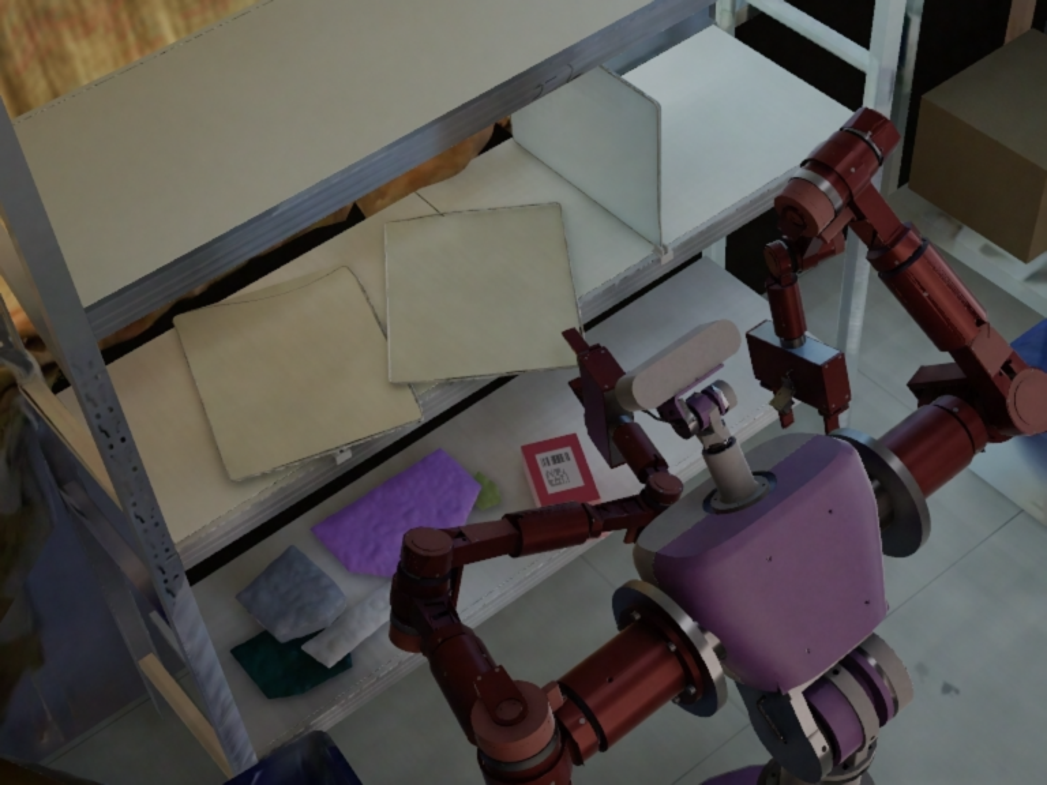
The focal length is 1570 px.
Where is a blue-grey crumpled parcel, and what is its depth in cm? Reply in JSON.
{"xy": [281, 592], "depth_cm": 279.8}
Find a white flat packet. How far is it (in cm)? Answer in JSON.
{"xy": [329, 649], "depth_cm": 275.2}
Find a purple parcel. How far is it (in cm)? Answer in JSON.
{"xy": [385, 511], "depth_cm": 295.7}
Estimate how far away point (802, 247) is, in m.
2.16
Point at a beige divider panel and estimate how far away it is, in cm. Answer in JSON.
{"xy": [266, 414], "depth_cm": 234.8}
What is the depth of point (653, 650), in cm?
172.2
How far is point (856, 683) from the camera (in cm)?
184.3
